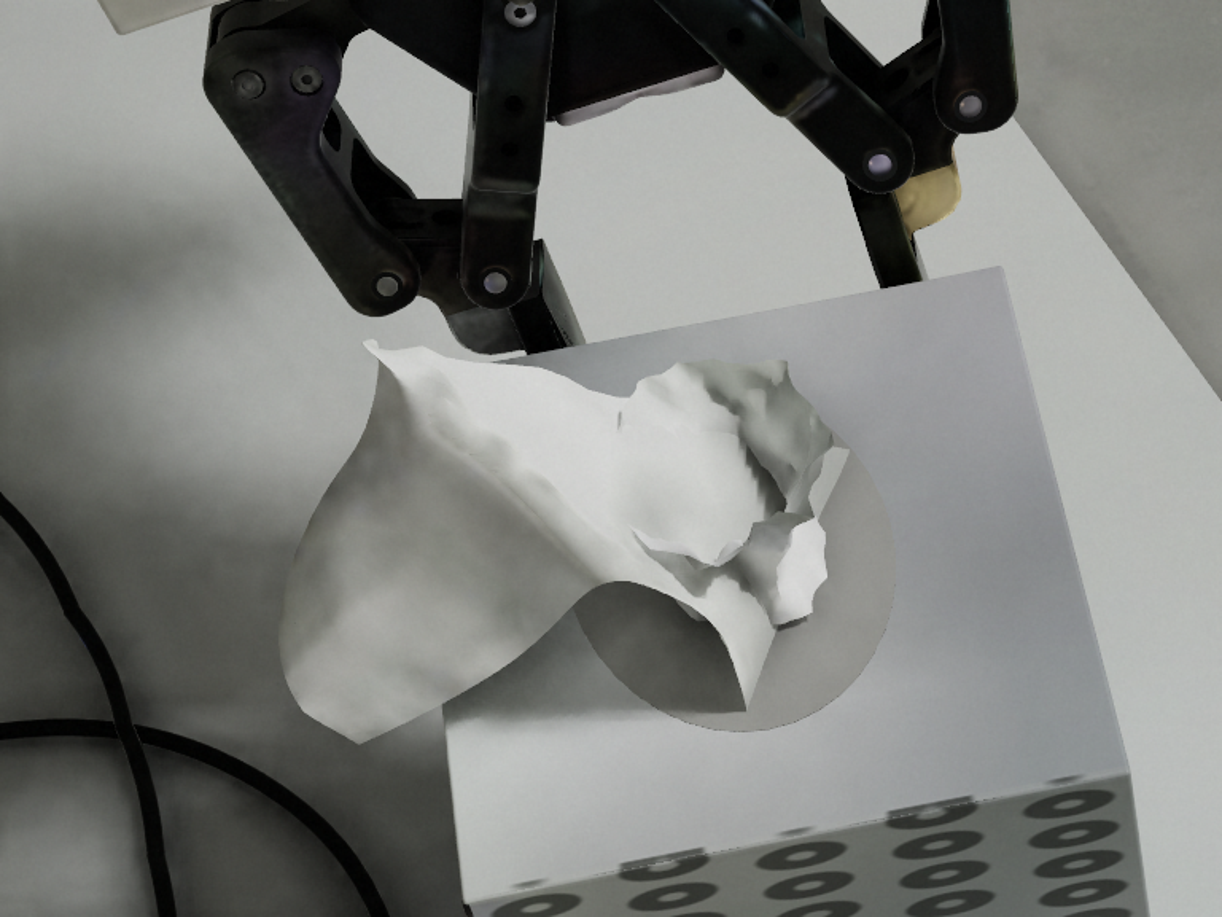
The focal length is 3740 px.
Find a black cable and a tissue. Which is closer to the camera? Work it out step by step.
Black cable: at (314, 823), depth ≈ 76.4 cm
Tissue: at (486, 527), depth ≈ 59.5 cm
Depths: 59.5 < 76.4
Closer: tissue
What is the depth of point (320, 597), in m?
0.620
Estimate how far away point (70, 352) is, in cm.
87.0
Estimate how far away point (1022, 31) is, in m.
0.892
